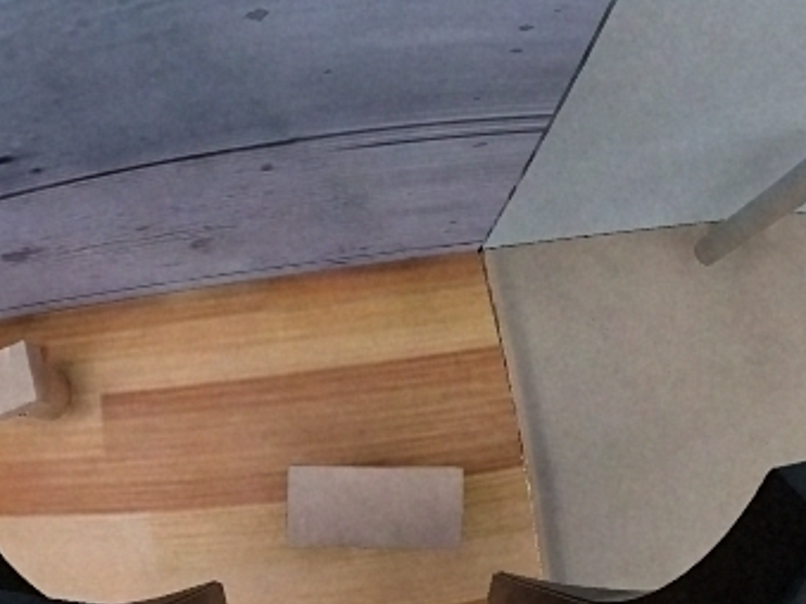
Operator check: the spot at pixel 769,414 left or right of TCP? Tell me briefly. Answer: Right, as far as I can tell.
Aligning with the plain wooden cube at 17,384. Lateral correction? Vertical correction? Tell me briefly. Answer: Just 14.4 cm to the left and 1.2 cm up.
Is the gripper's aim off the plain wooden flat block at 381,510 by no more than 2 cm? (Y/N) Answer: Y
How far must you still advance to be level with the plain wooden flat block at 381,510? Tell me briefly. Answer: Looks like 3.9 cm.
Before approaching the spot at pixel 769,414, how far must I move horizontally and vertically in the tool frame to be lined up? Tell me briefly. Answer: Shift 23.4 cm to the right and 1.9 cm down.
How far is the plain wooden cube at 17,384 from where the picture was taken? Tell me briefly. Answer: That's 22.5 cm.
